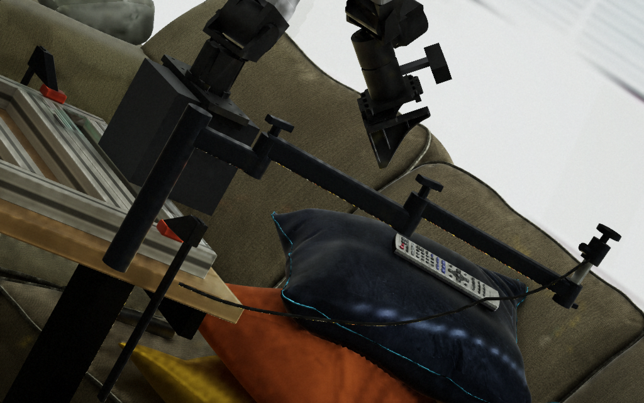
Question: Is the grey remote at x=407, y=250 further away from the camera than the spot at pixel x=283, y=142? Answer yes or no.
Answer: yes

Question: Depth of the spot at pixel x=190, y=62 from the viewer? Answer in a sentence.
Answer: Its depth is about 4.29 m.

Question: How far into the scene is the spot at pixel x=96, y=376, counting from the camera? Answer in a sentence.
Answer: The camera is 3.39 m from the spot at pixel x=96, y=376.

